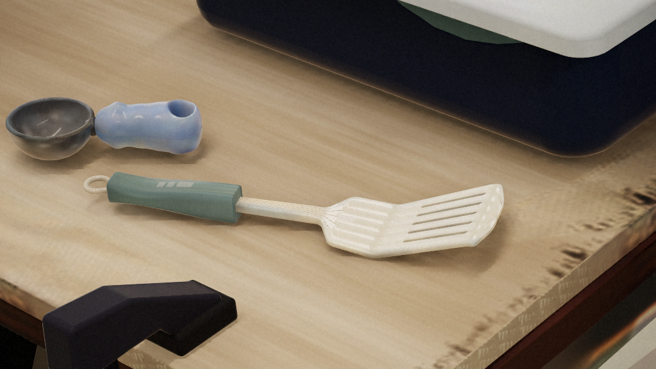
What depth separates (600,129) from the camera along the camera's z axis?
902 millimetres

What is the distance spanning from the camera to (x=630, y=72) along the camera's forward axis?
89.9cm

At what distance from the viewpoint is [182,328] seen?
0.827 metres

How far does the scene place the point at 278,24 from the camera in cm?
99.9

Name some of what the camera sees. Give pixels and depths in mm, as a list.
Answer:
- spatula (480, 213): 864 mm
- blue handled scoop (72, 124): 972 mm

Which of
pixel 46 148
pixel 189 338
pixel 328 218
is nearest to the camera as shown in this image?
pixel 189 338

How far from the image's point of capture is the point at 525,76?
0.897m

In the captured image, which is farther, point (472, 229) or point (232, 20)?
point (232, 20)

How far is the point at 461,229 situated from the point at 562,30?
0.291 feet

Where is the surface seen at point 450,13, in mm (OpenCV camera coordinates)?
(50, -70, 882)

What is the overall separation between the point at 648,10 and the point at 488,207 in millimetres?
102

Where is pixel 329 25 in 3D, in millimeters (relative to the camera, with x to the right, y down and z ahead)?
(1, -72, 973)

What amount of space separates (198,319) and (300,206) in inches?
3.42

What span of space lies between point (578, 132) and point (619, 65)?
0.033m

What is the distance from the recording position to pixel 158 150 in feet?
3.120

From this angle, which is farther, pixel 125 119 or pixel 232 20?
pixel 232 20

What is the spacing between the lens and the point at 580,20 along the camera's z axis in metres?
0.849

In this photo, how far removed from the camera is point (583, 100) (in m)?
0.892
